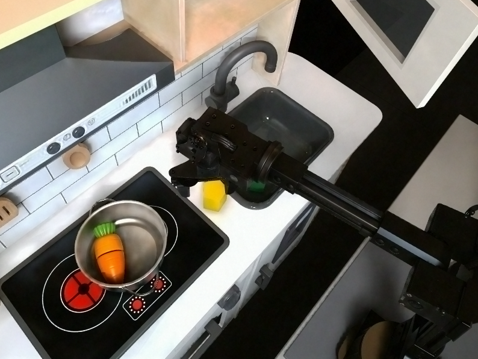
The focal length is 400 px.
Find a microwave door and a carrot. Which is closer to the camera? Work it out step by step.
Microwave door: pixel (397, 0), depth ≈ 43.9 cm
Carrot: pixel (107, 265), depth ≈ 53.6 cm
Depths: 43.9 < 53.6
Answer: microwave door
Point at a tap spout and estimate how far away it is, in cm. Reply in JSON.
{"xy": [223, 74], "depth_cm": 68.2}
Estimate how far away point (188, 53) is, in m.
0.469
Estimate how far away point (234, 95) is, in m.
0.750
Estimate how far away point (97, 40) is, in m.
0.471
